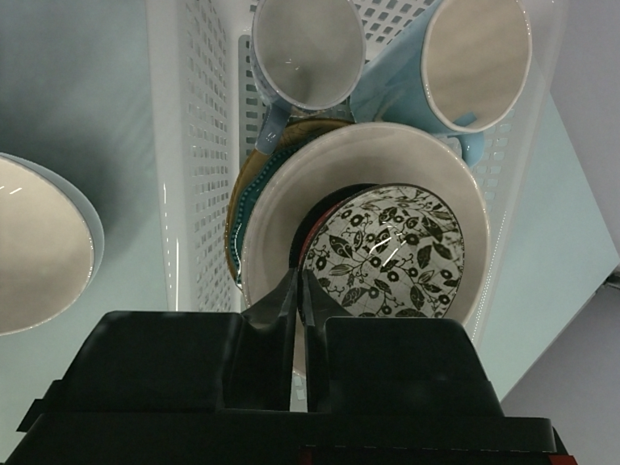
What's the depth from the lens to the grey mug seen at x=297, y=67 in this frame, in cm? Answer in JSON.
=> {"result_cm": 22.2}
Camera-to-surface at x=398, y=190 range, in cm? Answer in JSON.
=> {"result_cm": 15.1}
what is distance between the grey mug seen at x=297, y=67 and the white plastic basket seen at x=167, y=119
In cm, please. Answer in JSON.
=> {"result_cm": 14.4}
